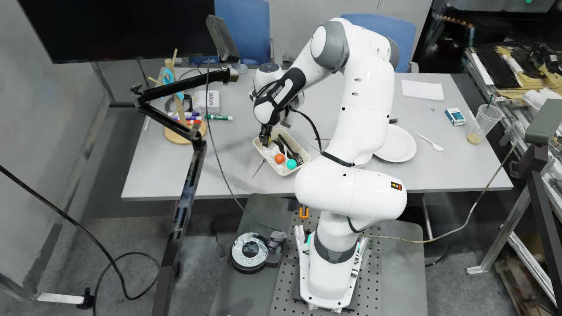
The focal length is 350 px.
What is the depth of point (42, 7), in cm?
123.6
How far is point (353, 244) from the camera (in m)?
0.917
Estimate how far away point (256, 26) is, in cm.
207.6
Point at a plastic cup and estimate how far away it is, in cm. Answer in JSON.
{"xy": [478, 131], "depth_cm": 154.0}
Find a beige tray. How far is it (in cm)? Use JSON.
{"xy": [291, 140], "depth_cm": 144.6}
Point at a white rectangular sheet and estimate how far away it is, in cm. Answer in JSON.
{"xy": [407, 91], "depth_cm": 180.4}
